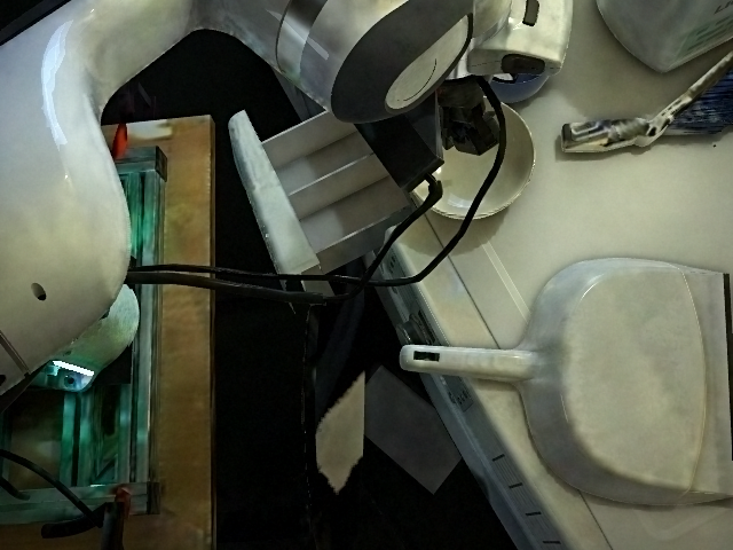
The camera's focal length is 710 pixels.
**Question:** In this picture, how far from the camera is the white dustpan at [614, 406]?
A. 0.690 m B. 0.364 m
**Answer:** A.

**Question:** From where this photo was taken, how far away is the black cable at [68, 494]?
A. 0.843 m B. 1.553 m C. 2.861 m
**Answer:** A.

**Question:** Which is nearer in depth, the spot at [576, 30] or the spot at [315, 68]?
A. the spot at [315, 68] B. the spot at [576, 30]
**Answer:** A.

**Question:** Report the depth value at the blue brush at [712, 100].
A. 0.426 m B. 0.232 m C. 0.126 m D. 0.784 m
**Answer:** D.

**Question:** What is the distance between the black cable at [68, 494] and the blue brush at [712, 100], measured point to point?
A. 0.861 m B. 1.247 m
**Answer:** A.

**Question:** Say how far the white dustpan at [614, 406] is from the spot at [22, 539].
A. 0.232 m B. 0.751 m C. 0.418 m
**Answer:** B.

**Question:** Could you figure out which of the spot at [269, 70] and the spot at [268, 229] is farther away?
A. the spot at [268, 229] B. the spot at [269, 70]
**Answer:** B.

